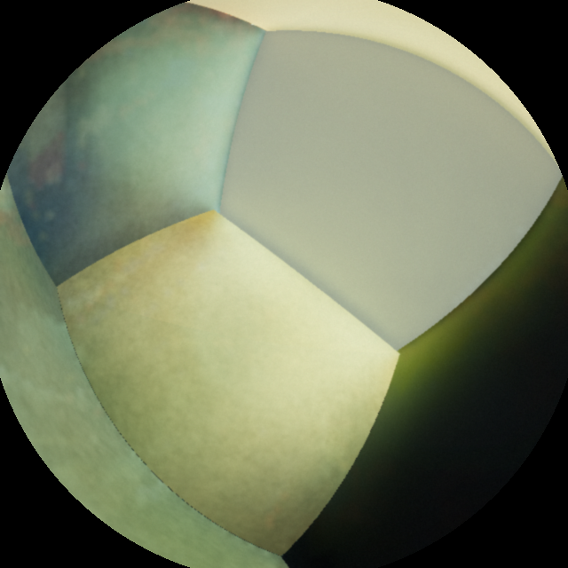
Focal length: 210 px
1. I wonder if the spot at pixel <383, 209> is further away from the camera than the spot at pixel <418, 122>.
yes
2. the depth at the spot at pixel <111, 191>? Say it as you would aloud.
fourteen centimetres
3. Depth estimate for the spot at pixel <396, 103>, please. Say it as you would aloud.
ten centimetres
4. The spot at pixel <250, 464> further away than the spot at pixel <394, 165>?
no
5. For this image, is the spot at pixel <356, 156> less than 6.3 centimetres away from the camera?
no
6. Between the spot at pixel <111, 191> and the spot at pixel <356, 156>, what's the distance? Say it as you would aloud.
twenty-three centimetres
